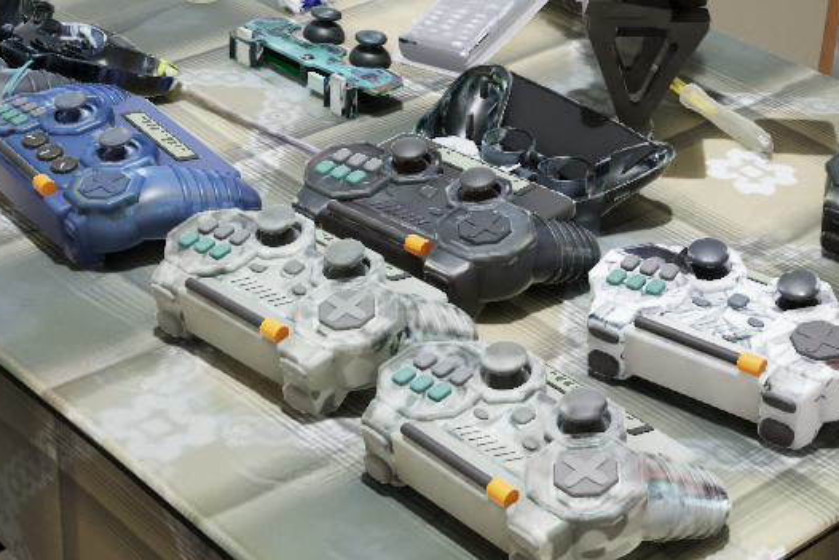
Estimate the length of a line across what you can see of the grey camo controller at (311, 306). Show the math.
True size ≈ 7.5 cm
Edge pixels: (269, 377), (351, 239)
Size in the image = √((351 - 269)² + (377 - 239)²) = 161 px
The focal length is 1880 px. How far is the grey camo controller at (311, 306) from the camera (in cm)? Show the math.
Depth = focal length · true size / size in the image = 1880 · 7.5 / 161 = 87.6 cm
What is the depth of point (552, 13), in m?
1.255
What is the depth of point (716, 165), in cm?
107.9
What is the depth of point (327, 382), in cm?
85.1
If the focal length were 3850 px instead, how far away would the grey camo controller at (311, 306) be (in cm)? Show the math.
Depth = focal length · true size / size in the image = 3850 · 7.5 / 161 = 179.3 cm
